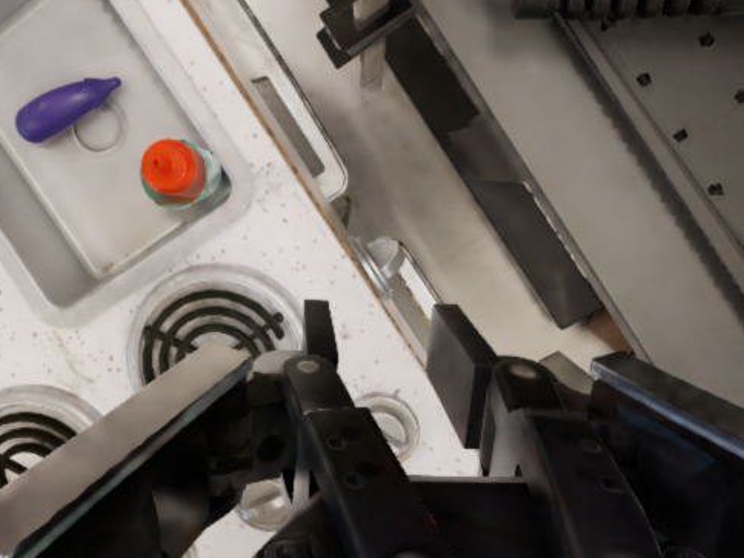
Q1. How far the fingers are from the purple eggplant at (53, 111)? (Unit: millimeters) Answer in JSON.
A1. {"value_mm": 376}

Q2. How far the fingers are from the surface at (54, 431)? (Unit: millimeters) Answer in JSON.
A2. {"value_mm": 356}

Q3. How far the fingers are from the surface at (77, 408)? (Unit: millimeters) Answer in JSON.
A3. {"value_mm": 334}

